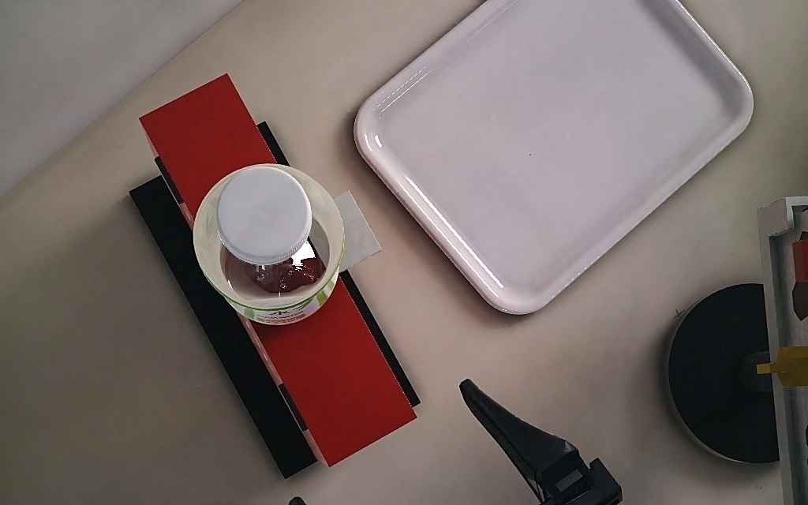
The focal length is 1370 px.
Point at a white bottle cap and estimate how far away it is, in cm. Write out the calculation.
Location: (278, 228)
Opposite edges: (263, 166), (263, 264)
Apparent size = 264 − 166 = 98 px
Actual size ≈ 4.1 cm
Distance = focal length × actual size / apparent size = 1370 × 4.1 / 98 = 57.3 cm
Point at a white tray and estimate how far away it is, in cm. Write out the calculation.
Location: (566, 101)
Opposite edges: (424, 229), (683, 5)
Apparent size = √((683 − 424)² + (229 − 5)²) = 342 px
Actual size ≈ 26.1 cm
Distance = focal length × actual size / apparent size = 1370 × 26.1 / 342 = 104.6 cm
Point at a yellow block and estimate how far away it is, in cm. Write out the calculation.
Location: (796, 368)
Opposite edges: (782, 348), (782, 385)
Apparent size = 385 − 348 = 37 px
Actual size ≈ 2.4 cm
Distance = focal length × actual size / apparent size = 1370 × 2.4 / 37 = 88.9 cm
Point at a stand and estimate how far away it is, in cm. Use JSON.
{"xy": [708, 409], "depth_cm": 98.5}
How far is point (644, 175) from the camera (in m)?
1.019
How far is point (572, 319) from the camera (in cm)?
100.3
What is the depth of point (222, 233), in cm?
56.6
